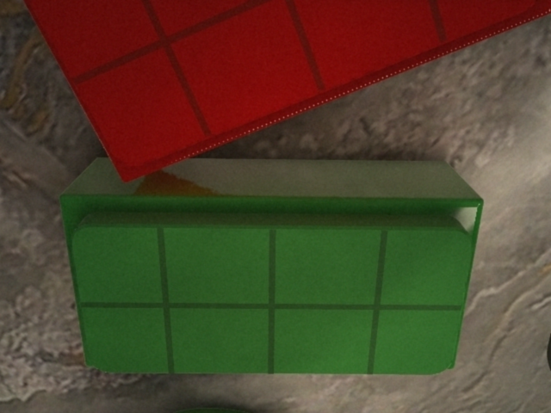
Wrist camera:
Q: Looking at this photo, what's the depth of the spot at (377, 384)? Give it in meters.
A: 0.118 m, roughly.
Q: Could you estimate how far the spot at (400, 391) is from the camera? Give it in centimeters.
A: That's 11.9 cm.
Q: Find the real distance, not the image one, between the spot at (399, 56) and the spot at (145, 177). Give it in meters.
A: It's about 0.044 m.
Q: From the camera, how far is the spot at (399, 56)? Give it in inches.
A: Depth: 2.6 in.
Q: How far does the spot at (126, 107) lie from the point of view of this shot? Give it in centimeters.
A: About 6.9 cm.
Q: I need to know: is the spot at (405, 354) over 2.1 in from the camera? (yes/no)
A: yes
